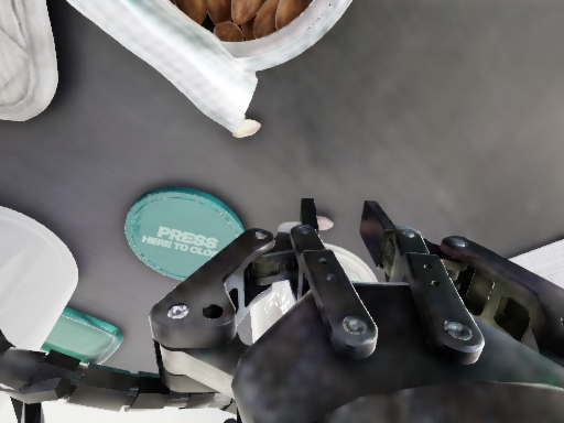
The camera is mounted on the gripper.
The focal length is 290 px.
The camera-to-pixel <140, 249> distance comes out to 220 millimeters.
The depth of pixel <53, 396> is 70 millimeters.
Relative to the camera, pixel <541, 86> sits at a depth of 154 millimeters.
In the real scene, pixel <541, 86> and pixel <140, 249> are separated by 269 millimeters, point to point.
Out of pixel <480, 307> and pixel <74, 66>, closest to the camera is pixel <480, 307>.
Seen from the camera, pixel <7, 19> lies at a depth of 127 millimeters.
